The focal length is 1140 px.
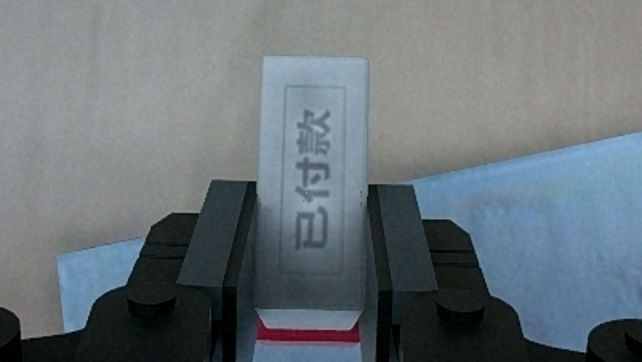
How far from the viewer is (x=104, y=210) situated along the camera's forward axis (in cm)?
24.9

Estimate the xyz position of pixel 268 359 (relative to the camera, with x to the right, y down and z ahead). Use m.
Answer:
(-0.011, 0.037, 0.240)

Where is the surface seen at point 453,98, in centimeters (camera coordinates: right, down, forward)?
(2.9, -1.8, 25.2)

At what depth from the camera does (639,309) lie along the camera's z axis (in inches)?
9.47

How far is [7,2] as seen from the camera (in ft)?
0.844

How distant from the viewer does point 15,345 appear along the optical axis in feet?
0.364

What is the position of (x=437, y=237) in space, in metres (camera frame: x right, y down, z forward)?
(0.015, 0.007, 0.149)

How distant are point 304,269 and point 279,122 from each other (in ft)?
0.065

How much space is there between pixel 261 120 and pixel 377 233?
24 millimetres

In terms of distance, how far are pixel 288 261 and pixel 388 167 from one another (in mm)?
103

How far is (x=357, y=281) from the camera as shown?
14.9 centimetres

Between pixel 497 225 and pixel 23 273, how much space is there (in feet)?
0.334

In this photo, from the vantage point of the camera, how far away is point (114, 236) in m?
0.249

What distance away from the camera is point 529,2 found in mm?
255

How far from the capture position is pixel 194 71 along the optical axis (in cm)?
25.4

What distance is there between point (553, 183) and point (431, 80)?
3.5 cm

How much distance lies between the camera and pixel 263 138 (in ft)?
0.499
